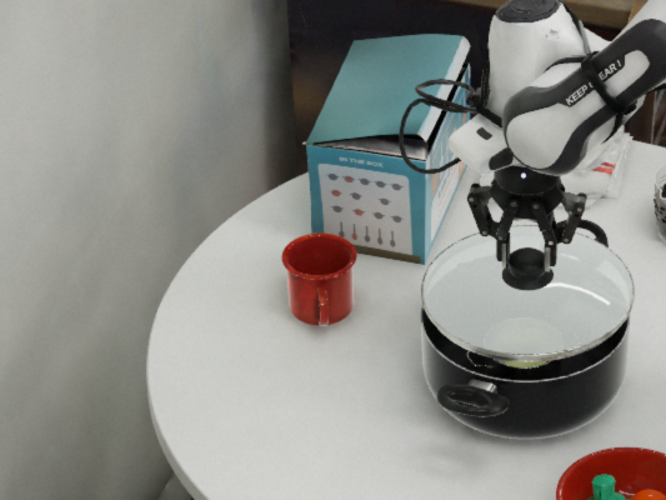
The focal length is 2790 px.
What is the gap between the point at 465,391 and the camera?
10.263 feet

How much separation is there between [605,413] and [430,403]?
20.5 cm

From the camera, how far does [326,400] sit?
329.2 cm

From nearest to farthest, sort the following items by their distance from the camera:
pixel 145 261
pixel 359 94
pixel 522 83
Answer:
pixel 522 83 → pixel 359 94 → pixel 145 261

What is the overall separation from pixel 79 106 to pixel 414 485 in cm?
76.6

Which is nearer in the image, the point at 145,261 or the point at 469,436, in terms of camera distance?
the point at 469,436

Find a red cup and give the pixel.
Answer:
[323, 299]

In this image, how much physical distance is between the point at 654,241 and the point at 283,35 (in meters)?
1.033

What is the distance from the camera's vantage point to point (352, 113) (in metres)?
3.451

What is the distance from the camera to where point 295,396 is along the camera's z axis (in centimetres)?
330.0

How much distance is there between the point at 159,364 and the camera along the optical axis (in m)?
3.358

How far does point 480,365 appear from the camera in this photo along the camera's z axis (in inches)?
127.43

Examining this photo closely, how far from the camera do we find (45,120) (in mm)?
3521

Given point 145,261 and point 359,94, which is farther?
point 145,261

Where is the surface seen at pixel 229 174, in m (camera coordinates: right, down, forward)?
(-0.157, -0.115, 4.237)

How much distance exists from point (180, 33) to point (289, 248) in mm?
632

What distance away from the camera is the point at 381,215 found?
346.5cm

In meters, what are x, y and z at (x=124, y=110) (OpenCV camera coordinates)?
(-0.282, -0.188, 3.775)
